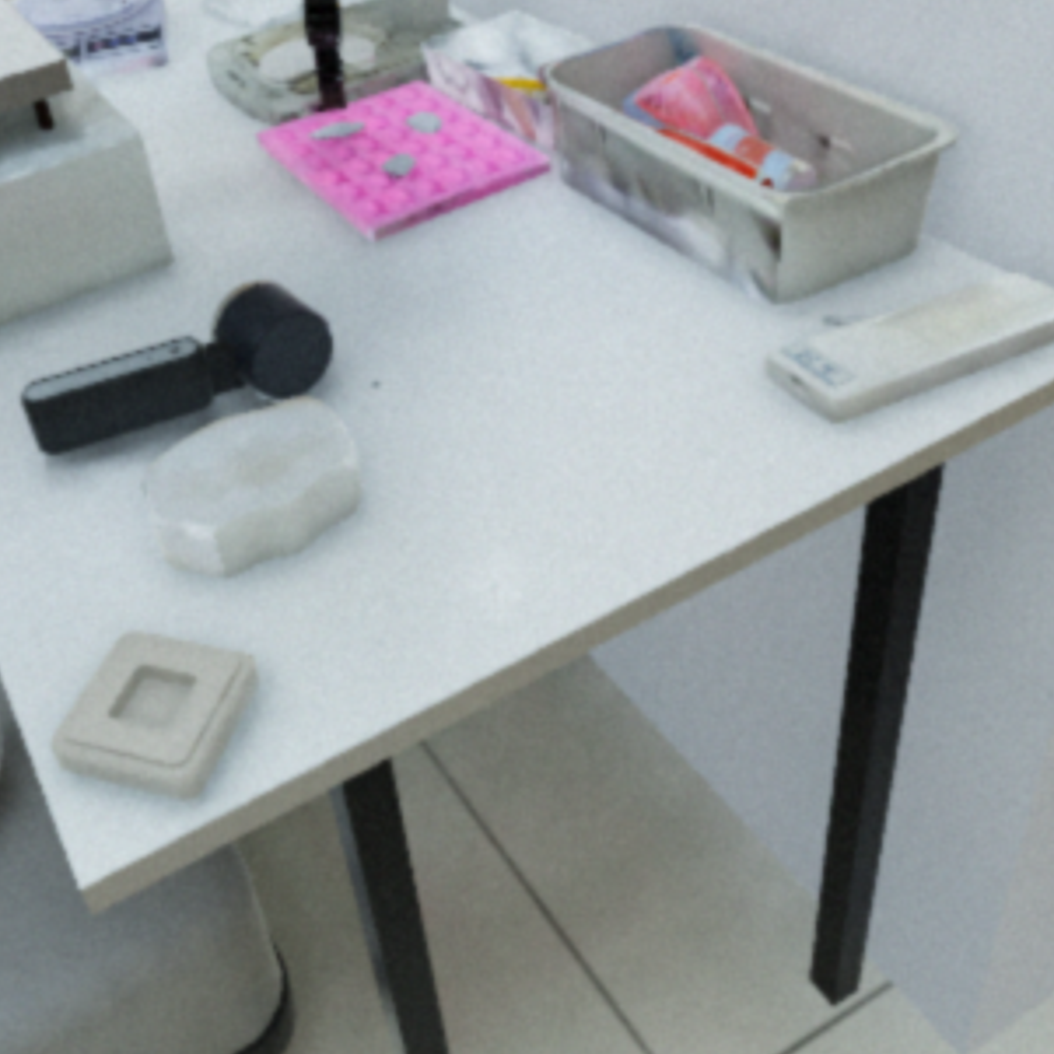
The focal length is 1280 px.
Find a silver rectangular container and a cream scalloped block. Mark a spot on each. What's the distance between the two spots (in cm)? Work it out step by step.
Silver rectangular container: pixel (747, 232), depth ≈ 72.9 cm
Cream scalloped block: pixel (295, 484), depth ≈ 61.9 cm
Offset in the image plane ≈ 28.6 cm
Depth offset = 72.9 - 61.9 = 11.0 cm
Distance = √(offset in the image plane² + depth offset²) = √(28.6² + 11.0²) = 30.6 cm
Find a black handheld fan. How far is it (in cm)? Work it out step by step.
Position in the image: (243, 330)
Edge pixels: (38, 448), (322, 315)
Size in the image = √((322 - 38)² + (448 - 315)²) = 314 px
Real size ≈ 17.2 cm
Distance from the camera = focal length · real size / size in the image = 1280 · 17.2 / 314 = 70.1 cm
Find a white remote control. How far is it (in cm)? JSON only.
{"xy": [880, 376], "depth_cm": 65.2}
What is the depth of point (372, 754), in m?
0.54
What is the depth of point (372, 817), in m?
0.71
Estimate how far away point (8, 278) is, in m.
0.83
